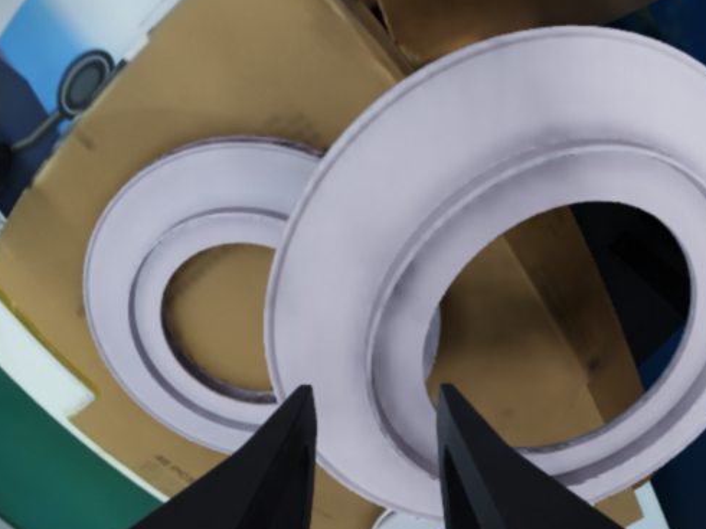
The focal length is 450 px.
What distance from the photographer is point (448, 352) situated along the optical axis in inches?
9.86

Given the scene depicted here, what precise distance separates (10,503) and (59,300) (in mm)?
362

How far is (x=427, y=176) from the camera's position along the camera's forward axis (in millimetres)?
112

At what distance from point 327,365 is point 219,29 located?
15.2 cm

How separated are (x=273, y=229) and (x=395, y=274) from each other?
0.10 meters

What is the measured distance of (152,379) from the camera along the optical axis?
24.6 centimetres

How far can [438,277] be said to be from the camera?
12.3cm

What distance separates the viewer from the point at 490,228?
11.7cm

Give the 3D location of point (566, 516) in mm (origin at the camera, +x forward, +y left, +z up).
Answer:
(48, -28, -33)

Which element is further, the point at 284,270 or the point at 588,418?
the point at 588,418

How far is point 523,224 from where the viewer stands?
0.22 metres

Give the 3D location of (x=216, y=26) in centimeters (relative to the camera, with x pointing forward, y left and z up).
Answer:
(17.9, 6.2, 10.7)

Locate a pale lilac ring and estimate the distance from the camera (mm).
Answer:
(247, 201), 201 mm

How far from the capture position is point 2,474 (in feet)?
1.14

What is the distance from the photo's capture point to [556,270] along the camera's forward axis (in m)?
0.23

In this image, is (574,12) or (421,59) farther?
(574,12)

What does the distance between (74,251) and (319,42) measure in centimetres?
17.4

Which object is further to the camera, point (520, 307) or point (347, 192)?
point (520, 307)
